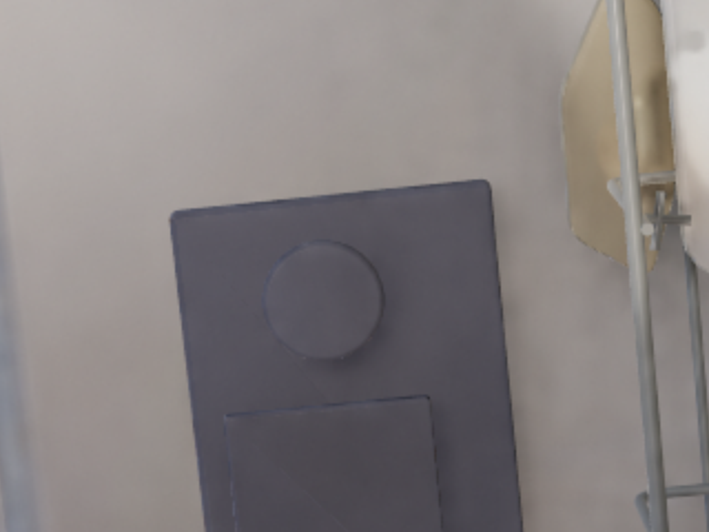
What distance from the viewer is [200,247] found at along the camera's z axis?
75.1cm

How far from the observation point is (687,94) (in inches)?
27.65

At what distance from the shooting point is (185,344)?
2.483 feet

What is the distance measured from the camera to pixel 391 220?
750 mm

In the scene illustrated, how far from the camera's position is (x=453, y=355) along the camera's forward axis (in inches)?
29.80

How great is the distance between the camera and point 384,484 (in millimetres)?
761

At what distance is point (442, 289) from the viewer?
753mm

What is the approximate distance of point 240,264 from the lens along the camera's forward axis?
29.61 inches
